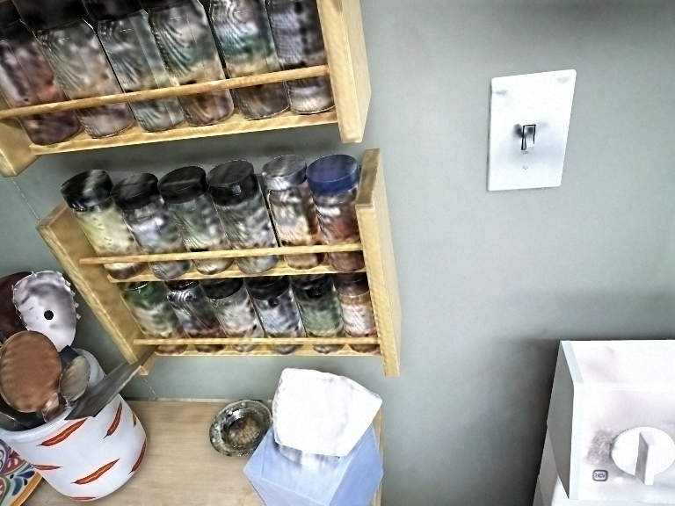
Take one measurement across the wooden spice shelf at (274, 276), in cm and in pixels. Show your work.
Real size ≈ 33.0 cm
Edges: (86, 301), (394, 261)
Size in the image = sqrt((394 - 86)^2 + (301 - 261)^2) = 311 px
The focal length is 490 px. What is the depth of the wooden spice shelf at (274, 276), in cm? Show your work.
Distance from the camera = focal length * real size / size in the image = 490 * 33.0 / 311 = 52.0 cm
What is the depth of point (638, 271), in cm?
52.9
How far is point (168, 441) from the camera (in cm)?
75.1
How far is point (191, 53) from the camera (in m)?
0.37
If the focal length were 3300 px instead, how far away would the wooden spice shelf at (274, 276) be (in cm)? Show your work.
Distance from the camera = focal length * real size / size in the image = 3300 * 33.0 / 311 = 350.2 cm
